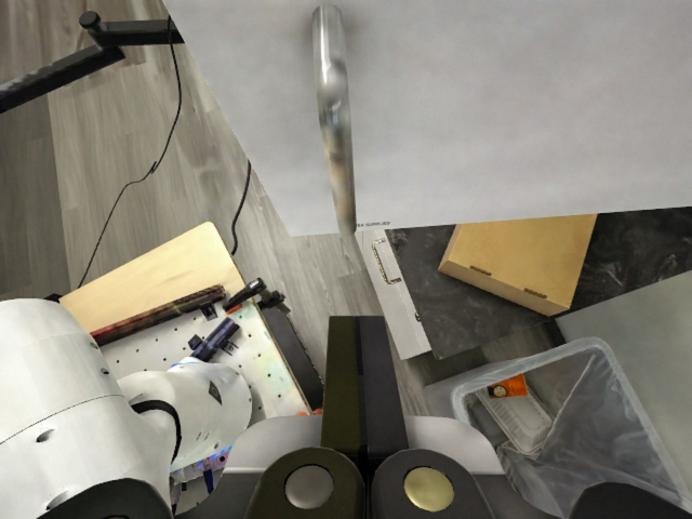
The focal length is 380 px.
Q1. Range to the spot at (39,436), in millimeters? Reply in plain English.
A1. The camera is 267 mm from the spot at (39,436).

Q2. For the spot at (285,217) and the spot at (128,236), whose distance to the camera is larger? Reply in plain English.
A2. My answer is the spot at (128,236).

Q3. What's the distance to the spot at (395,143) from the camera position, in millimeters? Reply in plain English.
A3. Its depth is about 176 mm.

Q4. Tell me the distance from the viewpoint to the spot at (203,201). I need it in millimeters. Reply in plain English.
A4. It's roughly 1766 mm from the lens.

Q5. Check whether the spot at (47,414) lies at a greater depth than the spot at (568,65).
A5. yes

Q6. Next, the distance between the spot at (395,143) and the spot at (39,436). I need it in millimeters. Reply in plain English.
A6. That's roughly 313 mm.

